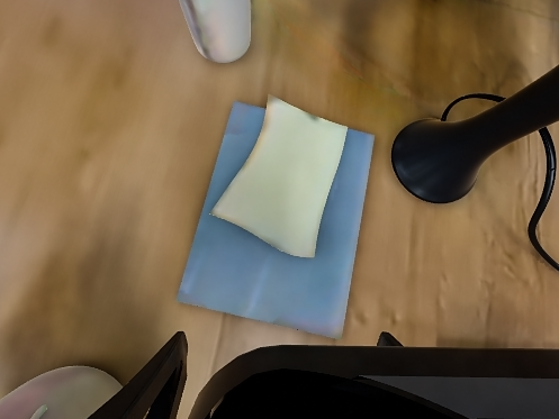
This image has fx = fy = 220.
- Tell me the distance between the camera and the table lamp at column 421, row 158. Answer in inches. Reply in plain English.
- The distance from the camera to the table lamp at column 421, row 158 is 9.4 inches.
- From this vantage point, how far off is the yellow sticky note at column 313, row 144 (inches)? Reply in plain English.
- The yellow sticky note at column 313, row 144 lies at roughly 9.4 inches from the camera.
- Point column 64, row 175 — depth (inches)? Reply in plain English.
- In camera coordinates, point column 64, row 175 has a depth of 9.1 inches.
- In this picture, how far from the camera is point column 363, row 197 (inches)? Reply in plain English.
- The distance between the lens and point column 363, row 197 is 9.6 inches.
